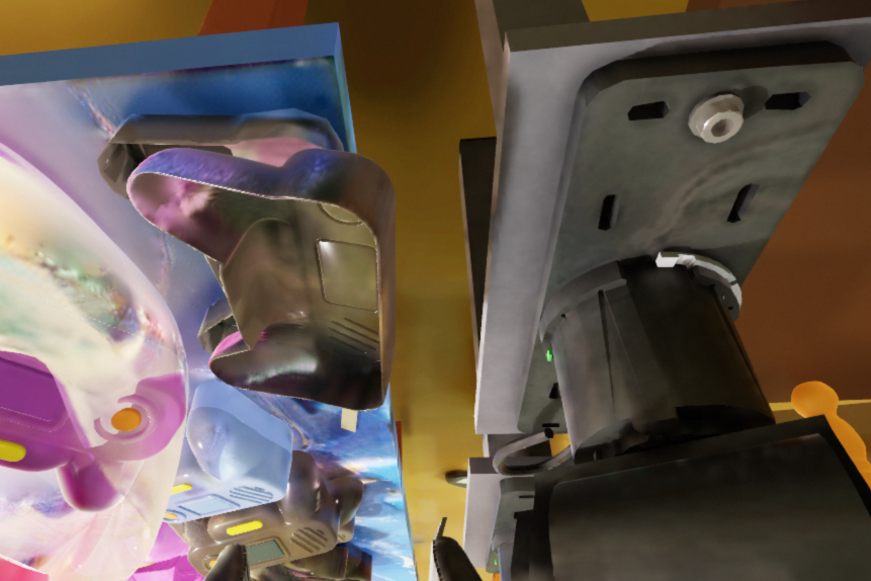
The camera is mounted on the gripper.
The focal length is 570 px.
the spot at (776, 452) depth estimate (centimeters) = 13.9
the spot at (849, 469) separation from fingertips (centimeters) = 12.9
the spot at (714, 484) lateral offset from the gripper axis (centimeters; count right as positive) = 8.9
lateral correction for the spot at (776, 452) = right
